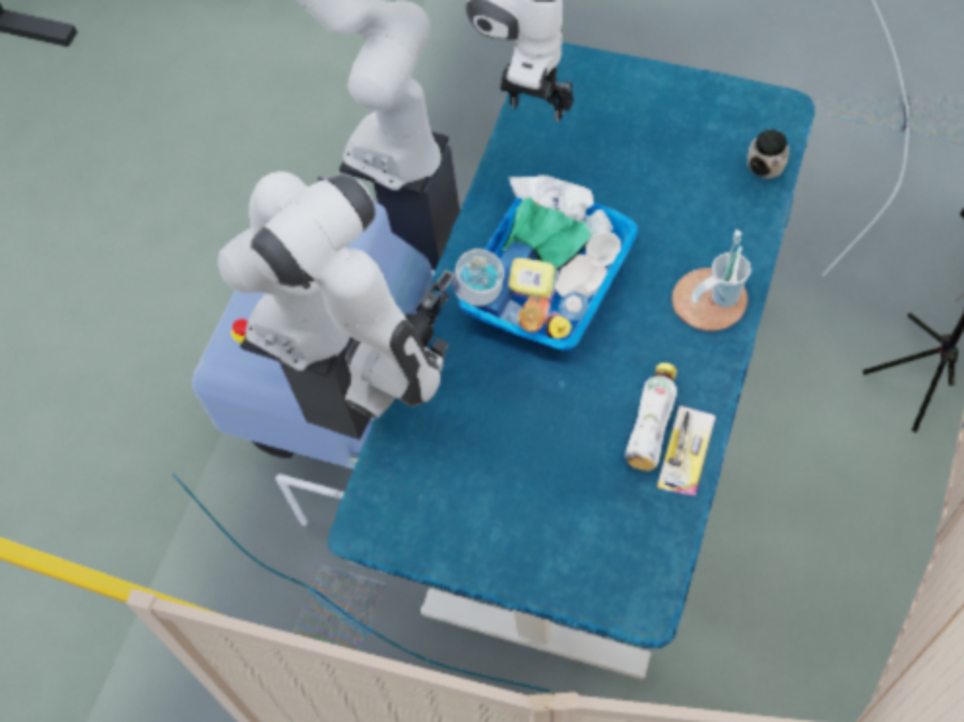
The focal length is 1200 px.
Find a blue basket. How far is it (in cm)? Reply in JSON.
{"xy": [629, 229], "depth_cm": 258.2}
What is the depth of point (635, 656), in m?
3.04
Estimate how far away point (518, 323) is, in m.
2.55
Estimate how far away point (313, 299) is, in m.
2.38
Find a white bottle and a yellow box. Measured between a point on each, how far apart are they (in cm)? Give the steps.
White bottle: pixel (662, 393), depth ~ 241.8 cm
Yellow box: pixel (528, 282), depth ~ 252.5 cm
Offset across the image ~ 35.8 cm
Depth offset = 252.5 - 241.8 = 10.7 cm
Total distance = sqrt(offset across the image**2 + depth offset**2) = sqrt(35.8**2 + 10.7**2) = 37.4 cm
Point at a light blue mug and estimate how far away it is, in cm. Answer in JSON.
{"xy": [720, 297], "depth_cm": 253.7}
